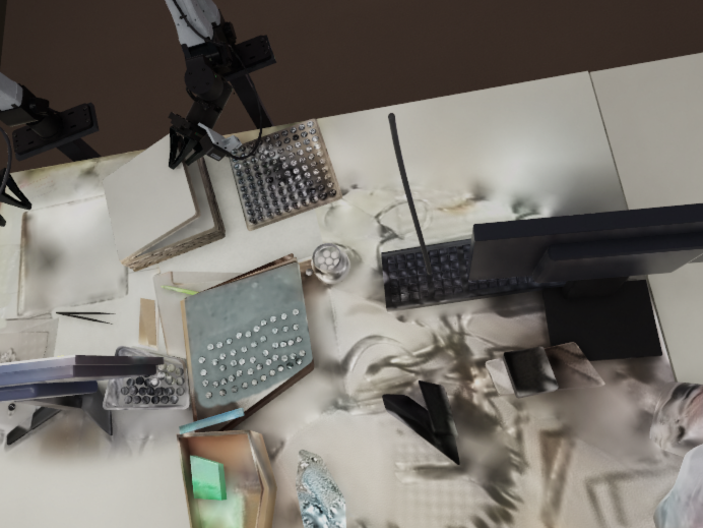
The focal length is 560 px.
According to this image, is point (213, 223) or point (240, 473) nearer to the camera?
point (240, 473)

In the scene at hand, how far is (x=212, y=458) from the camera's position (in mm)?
1026

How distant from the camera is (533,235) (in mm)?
766

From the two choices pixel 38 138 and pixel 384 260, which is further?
pixel 38 138

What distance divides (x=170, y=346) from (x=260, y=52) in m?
0.716

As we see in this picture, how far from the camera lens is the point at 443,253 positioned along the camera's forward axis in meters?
1.117

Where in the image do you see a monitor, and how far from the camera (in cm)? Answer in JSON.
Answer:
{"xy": [59, 376], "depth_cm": 83.0}

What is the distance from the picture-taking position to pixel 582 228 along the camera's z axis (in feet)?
2.480

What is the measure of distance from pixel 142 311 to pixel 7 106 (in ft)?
1.730

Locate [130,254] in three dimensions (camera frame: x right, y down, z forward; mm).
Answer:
(-458, -19, 1181)

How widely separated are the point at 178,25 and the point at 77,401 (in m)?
0.764

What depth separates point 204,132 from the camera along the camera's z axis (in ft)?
3.785

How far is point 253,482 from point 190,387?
22.5 cm

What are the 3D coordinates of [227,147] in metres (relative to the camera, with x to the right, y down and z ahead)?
(-0.248, -0.233, 1.133)

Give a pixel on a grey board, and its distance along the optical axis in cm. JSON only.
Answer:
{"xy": [247, 308], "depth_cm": 112.6}

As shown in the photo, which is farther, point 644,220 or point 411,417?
point 411,417

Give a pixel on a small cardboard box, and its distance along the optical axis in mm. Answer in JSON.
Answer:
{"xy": [226, 474], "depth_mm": 1012}

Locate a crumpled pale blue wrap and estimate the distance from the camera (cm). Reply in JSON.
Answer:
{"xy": [313, 480], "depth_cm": 96.2}

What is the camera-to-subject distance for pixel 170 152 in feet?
3.849

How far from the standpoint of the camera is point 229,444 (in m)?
1.031

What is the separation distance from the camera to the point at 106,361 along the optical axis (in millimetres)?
897
